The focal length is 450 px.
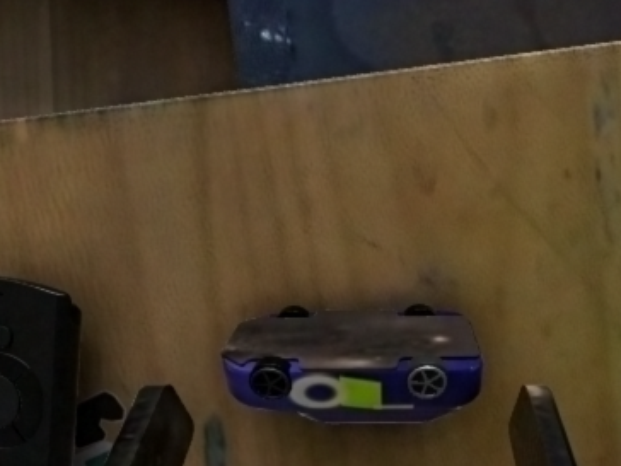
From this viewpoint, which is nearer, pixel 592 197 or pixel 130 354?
pixel 592 197

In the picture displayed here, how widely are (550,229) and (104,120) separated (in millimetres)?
141

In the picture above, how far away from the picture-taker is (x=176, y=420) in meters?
0.113

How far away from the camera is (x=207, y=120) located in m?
0.150

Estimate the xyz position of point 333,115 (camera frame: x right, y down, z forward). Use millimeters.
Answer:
(8, -35, 143)

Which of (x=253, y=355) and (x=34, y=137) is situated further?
(x=34, y=137)

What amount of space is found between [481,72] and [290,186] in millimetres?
67

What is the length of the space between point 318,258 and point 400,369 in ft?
0.161

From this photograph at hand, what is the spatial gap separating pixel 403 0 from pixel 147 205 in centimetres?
62.6

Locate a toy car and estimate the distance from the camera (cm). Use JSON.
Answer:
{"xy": [318, 357], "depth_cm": 11.1}

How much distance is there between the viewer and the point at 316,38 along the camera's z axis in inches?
26.91

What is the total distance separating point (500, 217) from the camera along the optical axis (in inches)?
5.18

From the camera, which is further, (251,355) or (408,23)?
(408,23)

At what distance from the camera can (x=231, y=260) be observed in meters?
0.147

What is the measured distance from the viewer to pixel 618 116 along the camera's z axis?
0.127m

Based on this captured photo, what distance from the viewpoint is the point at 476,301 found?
0.132 m

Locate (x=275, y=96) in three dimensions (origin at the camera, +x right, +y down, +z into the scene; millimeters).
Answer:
(-9, -40, 147)

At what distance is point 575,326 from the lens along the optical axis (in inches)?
4.94
